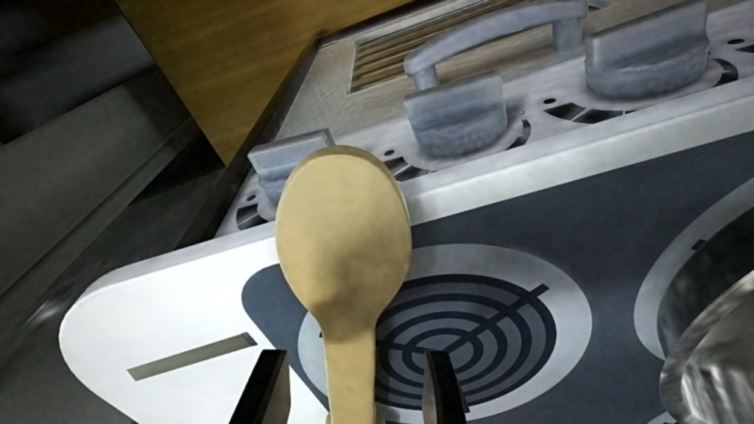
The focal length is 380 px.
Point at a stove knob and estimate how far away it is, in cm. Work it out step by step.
Location: (614, 58)
Edges: (638, 17), (664, 93)
Size in pixels = sqrt((664 - 638)^2 + (93 - 17)^2) = 80 px
Real size: about 3.0 cm
Distance = focal length * real size / size in pixels = 380 * 3.0 / 80 = 14.2 cm
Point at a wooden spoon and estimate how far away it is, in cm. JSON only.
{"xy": [330, 224], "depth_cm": 10.4}
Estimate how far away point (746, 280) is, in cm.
9.3
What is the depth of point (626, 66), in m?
0.14
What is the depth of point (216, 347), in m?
0.15
